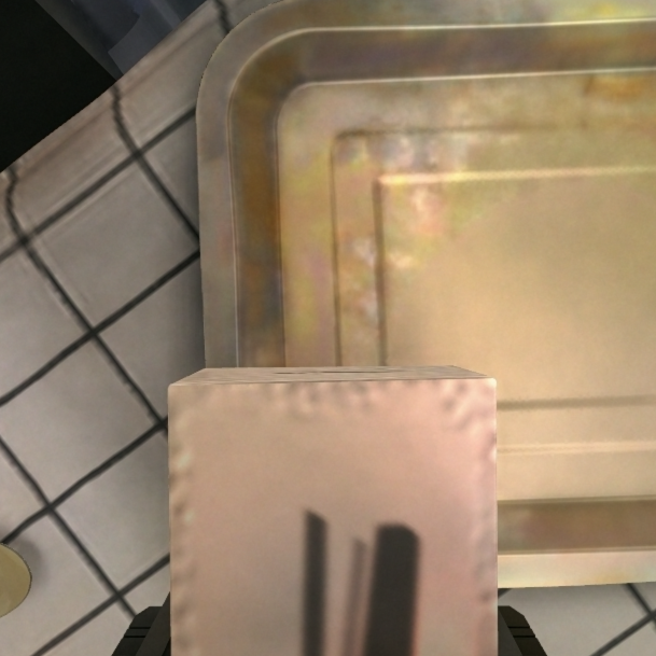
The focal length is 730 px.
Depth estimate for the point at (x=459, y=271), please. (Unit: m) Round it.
0.24 m
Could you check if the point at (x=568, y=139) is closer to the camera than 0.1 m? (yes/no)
no
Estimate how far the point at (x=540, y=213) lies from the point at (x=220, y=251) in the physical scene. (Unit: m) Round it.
0.11 m
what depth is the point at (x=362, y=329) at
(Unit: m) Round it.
0.24 m
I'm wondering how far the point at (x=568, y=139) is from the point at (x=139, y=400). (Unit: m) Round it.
0.17 m
